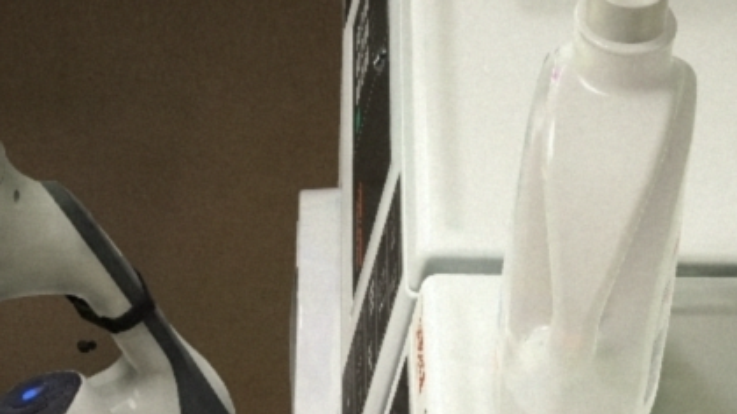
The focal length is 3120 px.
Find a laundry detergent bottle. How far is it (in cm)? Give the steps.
Location: (616, 107)
Opposite edges: (509, 226), (679, 249)
Span in pixels = sqrt((679 - 509)**2 + (249 - 226)**2) = 172 px
Actual span ~ 10.3 cm
Distance = focal length * actual span / span in pixels = 3120 * 10.3 / 172 = 186.8 cm
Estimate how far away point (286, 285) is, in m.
3.655
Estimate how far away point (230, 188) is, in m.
3.767
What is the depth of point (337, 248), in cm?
249.2
